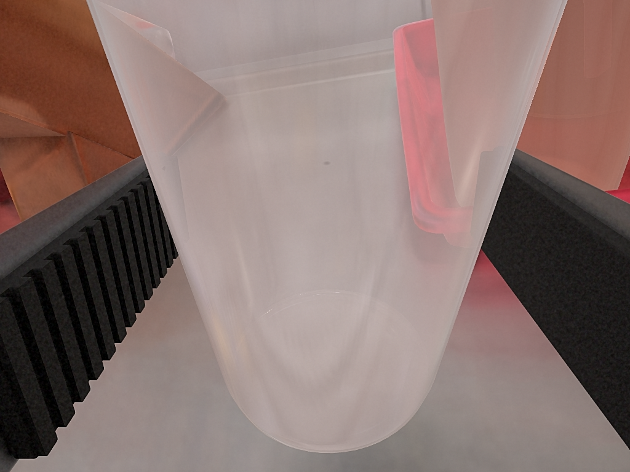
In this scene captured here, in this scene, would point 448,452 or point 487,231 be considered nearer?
point 487,231

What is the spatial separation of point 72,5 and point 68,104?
0.199 feet

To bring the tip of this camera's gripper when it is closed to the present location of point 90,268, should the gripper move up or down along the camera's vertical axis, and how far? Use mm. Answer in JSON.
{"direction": "down", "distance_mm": 17}

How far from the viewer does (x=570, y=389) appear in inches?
5.81

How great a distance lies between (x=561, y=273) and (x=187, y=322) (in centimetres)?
17.8

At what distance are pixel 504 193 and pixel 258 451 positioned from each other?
0.396ft

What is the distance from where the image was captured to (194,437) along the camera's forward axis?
0.163 m

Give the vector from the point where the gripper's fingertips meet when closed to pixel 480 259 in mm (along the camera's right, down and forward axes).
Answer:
(72, 23, 91)

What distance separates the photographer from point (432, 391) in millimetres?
158

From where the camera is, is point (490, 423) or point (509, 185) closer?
point (509, 185)

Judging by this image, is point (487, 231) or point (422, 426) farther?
point (422, 426)

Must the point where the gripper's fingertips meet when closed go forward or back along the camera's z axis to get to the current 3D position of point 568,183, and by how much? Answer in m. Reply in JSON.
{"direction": "back", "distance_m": 0.038}

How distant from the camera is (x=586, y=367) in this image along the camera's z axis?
2.34 inches

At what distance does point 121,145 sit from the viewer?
31.4 cm

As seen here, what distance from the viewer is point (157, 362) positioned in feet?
0.642

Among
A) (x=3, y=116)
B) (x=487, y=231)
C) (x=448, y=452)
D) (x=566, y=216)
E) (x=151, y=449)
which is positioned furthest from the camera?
(x=3, y=116)

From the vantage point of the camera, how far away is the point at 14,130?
27.0cm

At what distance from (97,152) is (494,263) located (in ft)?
0.899

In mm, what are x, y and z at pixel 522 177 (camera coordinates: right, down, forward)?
(37, -10, 79)

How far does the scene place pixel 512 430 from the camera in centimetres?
14.1

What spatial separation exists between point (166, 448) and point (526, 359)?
0.438 feet

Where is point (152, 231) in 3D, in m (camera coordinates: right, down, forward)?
(-0.031, -0.001, 0.086)

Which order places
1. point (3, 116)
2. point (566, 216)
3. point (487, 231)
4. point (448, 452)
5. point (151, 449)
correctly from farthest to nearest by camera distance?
point (3, 116) > point (151, 449) > point (448, 452) > point (487, 231) > point (566, 216)

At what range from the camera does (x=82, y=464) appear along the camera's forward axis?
16.5 centimetres

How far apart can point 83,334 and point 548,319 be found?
0.223 feet

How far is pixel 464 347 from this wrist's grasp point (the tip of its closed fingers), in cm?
9.5

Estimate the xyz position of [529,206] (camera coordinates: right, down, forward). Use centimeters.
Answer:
(3.6, -0.5, 7.5)
